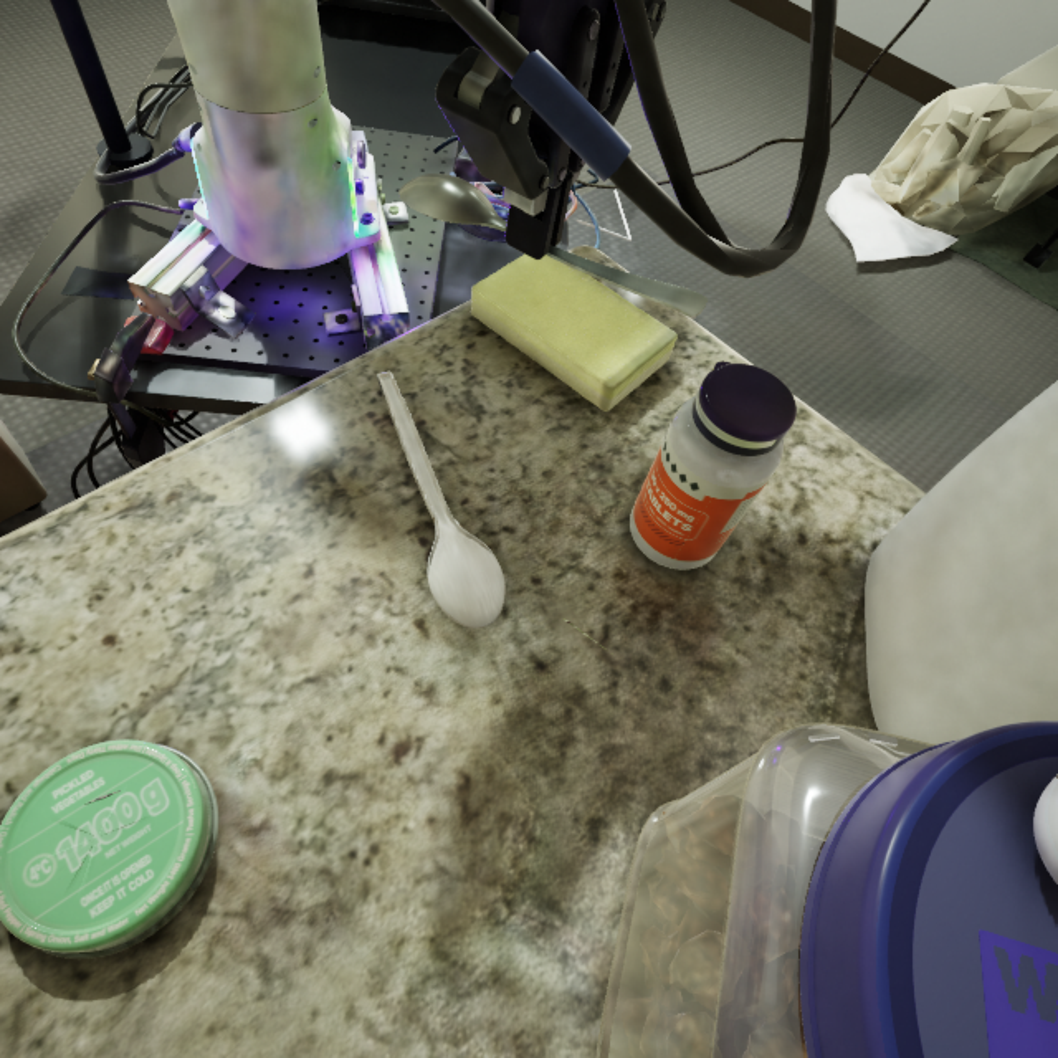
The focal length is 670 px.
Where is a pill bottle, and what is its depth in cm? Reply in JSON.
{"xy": [678, 533], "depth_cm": 32.2}
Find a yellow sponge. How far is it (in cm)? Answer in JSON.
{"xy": [605, 328], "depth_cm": 41.0}
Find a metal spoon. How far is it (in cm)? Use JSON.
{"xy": [435, 190], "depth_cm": 33.3}
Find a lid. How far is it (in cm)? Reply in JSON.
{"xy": [151, 832], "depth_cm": 24.6}
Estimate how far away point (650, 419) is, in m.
0.41
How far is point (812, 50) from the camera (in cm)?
15.9
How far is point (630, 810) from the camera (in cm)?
28.6
